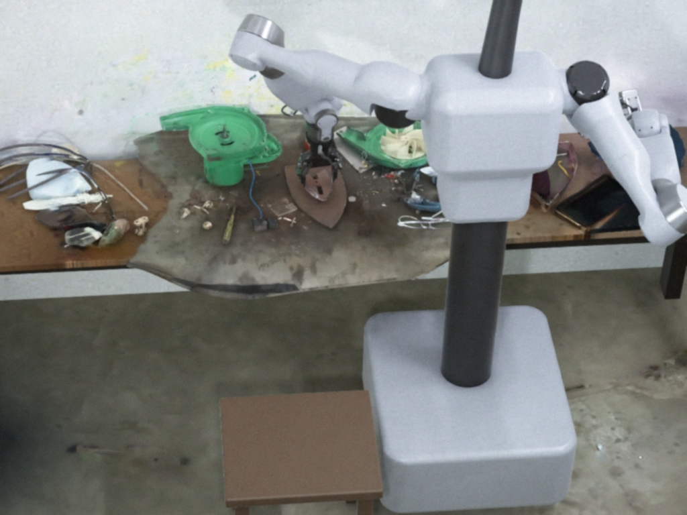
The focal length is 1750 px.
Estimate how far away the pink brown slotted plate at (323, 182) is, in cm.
457.7
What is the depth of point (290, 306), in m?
4.938
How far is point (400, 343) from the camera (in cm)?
445.7
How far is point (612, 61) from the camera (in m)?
4.568
